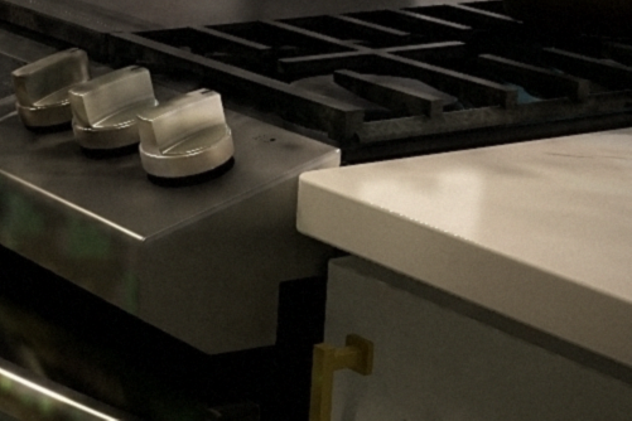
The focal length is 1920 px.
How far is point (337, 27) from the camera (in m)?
1.36
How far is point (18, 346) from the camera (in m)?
1.22
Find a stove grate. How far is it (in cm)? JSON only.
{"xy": [336, 122], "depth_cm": 108.2}
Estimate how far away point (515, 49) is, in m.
1.54
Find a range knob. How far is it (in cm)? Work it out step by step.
Position in the image: (169, 151)
Endpoints: (138, 149), (225, 123)
Size in pixels = sqrt((225 - 138)^2 + (149 - 123)^2) = 91 px
Actual size ≈ 5.0 cm
Distance from the camera = focal length * actual size / size in pixels = 1920 * 5.0 / 91 = 105.5 cm
